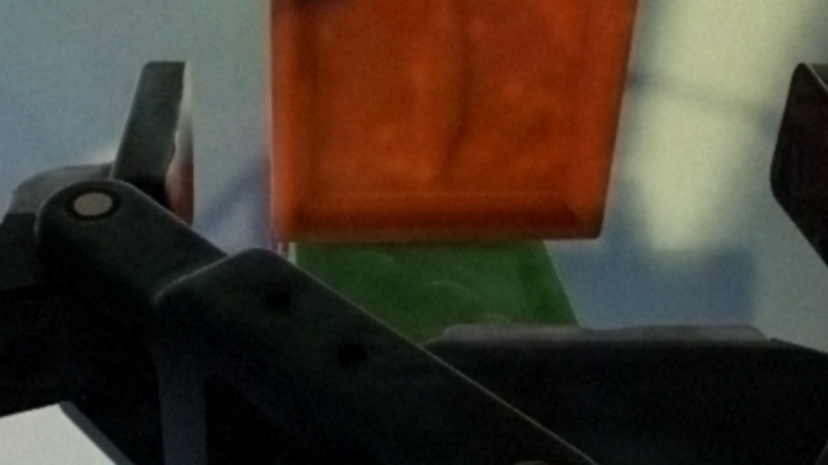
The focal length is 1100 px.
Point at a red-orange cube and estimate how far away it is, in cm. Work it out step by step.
Pixel: (498, 38)
Endpoints: (269, 36), (632, 36)
Apparent span = 632 − 269 = 363 px
True span ≈ 5.3 cm
Distance from the camera = focal length × true span / apparent span = 1100 × 5.3 / 363 = 16.1 cm
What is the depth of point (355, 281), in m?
0.220
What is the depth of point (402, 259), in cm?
22.8
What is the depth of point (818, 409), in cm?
9.1
